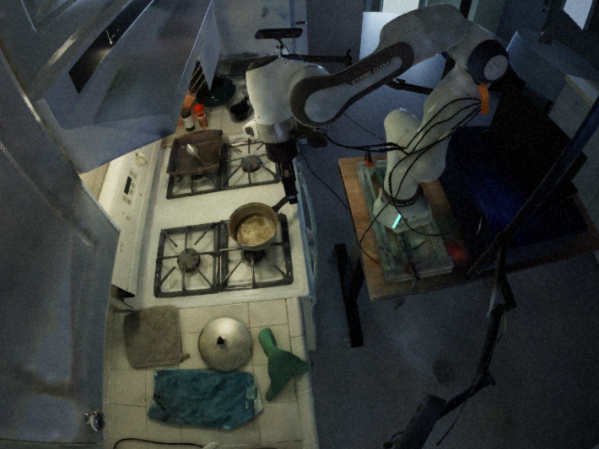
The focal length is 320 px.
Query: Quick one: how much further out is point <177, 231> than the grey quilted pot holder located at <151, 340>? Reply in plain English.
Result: My estimate is 23.4cm.
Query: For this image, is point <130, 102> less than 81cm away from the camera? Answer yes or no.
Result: Yes.
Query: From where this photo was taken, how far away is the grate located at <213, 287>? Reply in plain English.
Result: It's 95.0cm away.
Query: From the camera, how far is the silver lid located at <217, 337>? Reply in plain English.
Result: 84.6cm, roughly.
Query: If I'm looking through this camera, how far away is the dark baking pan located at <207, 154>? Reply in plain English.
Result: 125.6cm, roughly.
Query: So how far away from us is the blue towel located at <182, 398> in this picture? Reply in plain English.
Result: 76.2cm from the camera.
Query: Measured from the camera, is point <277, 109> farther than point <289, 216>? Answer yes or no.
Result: No.
